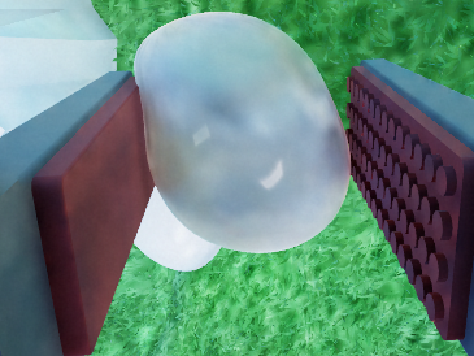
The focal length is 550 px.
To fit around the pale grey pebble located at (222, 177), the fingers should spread four centimetres.
